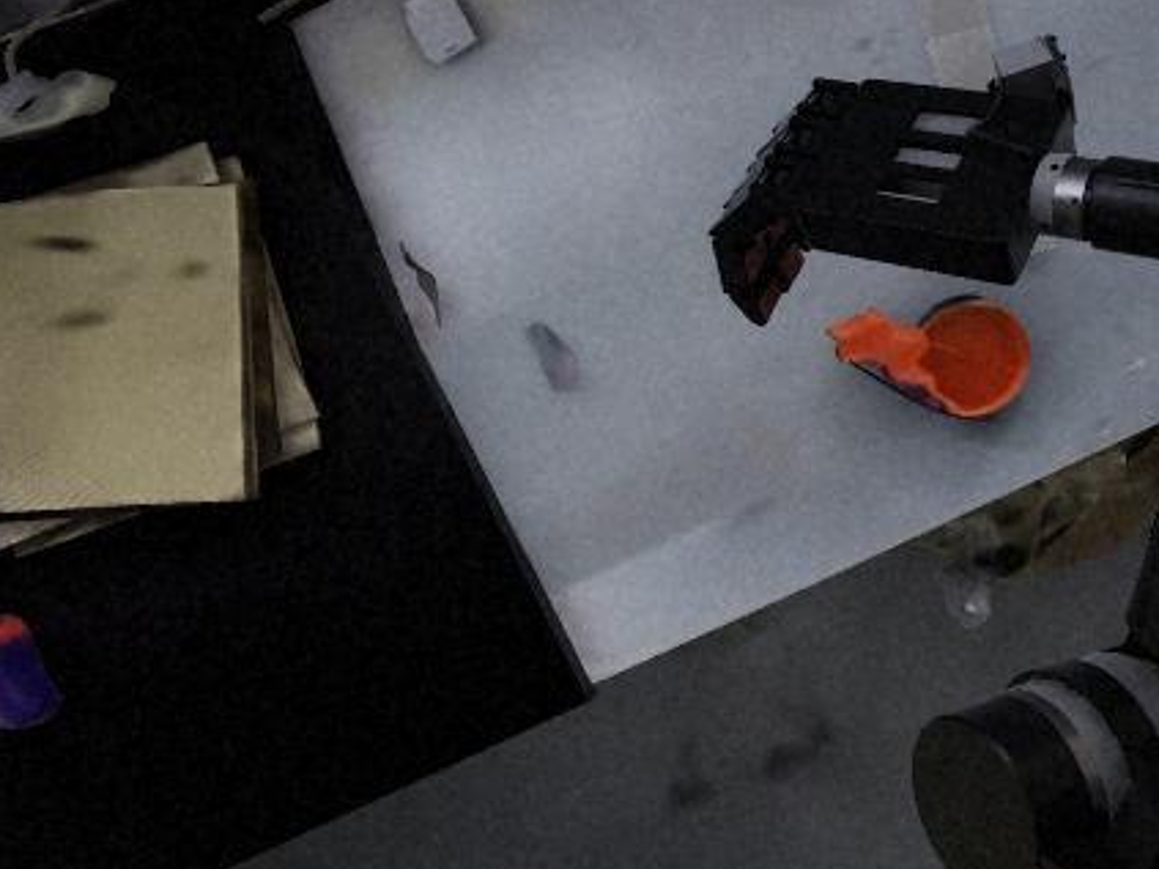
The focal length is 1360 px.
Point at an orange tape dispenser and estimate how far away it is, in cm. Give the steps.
Position in the image: (974, 371)
Edge pixels: (904, 396), (954, 296)
Apparent span = √((954 - 904)² + (396 - 296)²) = 112 px
Real span ≈ 8.5 cm
Distance = focal length × real span / apparent span = 1360 × 8.5 / 112 = 103.2 cm
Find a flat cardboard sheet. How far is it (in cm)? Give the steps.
Position in the image: (36, 308)
Edge pixels: (85, 192), (100, 506)
Apparent span = √((100 - 85)² + (506 - 192)²) = 314 px
Real span ≈ 24.4 cm
Distance = focal length × real span / apparent span = 1360 × 24.4 / 314 = 105.7 cm
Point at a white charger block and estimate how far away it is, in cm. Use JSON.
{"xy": [437, 4], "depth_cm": 111.3}
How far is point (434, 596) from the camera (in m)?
1.072
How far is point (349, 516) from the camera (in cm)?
108.5
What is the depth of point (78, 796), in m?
1.098
